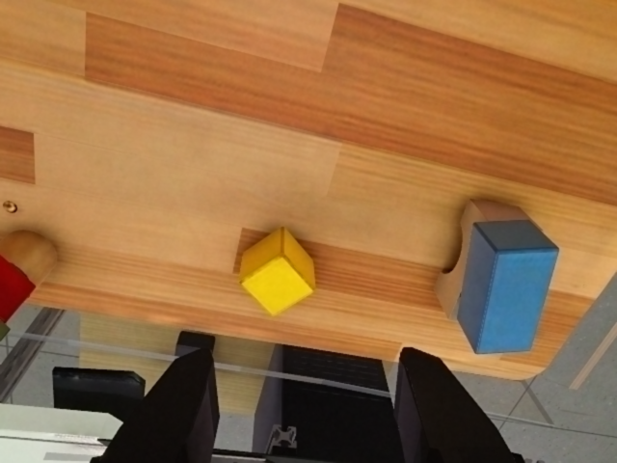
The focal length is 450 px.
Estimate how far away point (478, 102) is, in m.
0.222
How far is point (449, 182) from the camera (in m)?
0.242
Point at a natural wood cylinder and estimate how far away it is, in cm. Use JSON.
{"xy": [16, 246], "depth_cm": 23.1}
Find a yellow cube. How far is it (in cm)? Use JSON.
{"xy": [274, 269], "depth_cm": 22.8}
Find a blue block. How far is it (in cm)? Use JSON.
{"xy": [525, 269], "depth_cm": 20.0}
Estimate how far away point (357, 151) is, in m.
0.232
